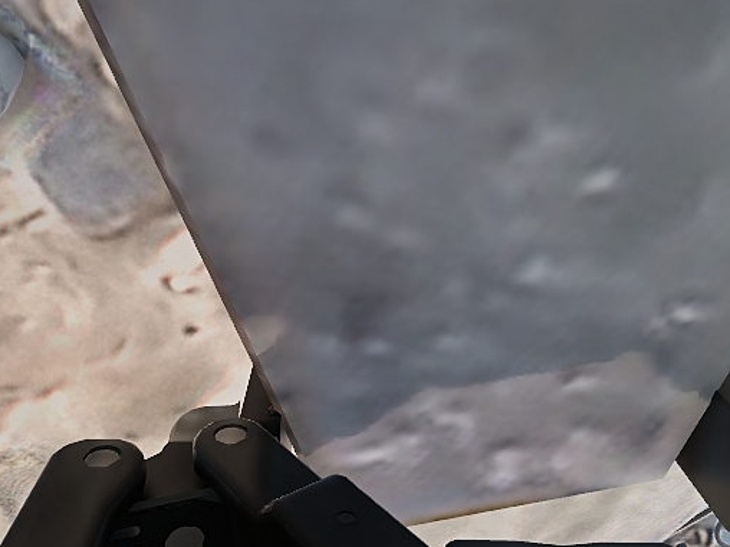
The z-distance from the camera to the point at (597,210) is 107 millimetres.
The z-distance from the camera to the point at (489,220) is 104 millimetres.
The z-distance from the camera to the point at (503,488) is 148 millimetres.
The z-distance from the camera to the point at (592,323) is 123 millimetres.
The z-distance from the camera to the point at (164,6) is 75 millimetres.
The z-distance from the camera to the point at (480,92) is 90 millimetres.
